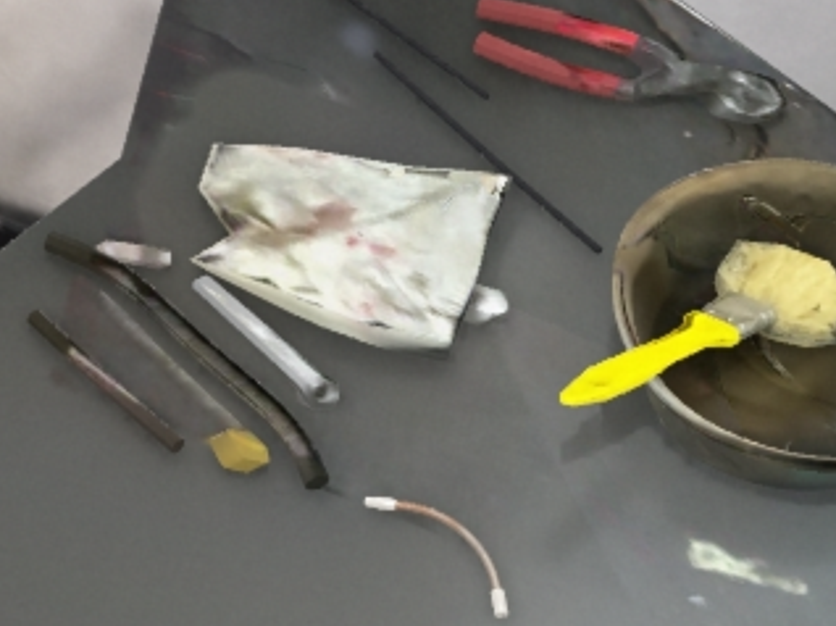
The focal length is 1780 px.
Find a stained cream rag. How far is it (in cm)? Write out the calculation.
Position in the image: (343, 211)
Edge pixels: (231, 236), (479, 268)
Apparent span = sqrt((479 - 231)^2 + (268 - 236)^2) = 250 px
True span: about 14.1 cm
Distance from the camera = focal length * true span / apparent span = 1780 * 14.1 / 250 = 100.4 cm
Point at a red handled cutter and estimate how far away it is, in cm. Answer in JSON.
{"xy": [669, 69], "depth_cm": 106.3}
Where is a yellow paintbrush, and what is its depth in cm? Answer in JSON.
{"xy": [768, 295], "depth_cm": 93.0}
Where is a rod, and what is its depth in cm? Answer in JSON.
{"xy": [38, 324], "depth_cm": 102.8}
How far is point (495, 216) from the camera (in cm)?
100.5
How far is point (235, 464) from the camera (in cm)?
95.3
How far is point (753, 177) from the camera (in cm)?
94.7
